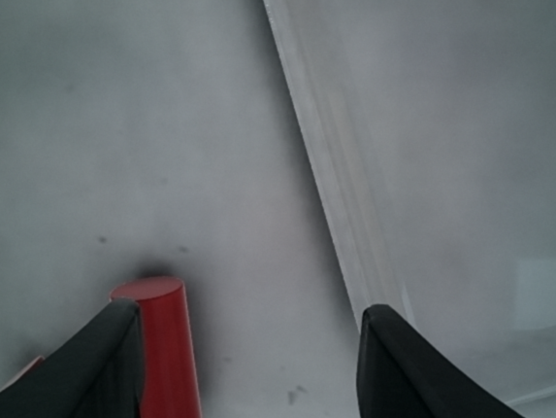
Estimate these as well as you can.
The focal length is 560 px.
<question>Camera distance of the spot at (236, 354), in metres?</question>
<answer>0.201 metres</answer>
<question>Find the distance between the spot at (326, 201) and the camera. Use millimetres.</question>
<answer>177 millimetres</answer>
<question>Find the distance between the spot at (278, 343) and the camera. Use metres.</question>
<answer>0.200 metres</answer>
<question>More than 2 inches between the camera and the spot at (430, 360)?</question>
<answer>yes</answer>
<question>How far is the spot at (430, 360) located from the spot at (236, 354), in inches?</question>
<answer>4.7 inches</answer>
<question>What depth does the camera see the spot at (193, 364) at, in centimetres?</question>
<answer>18.7 centimetres</answer>
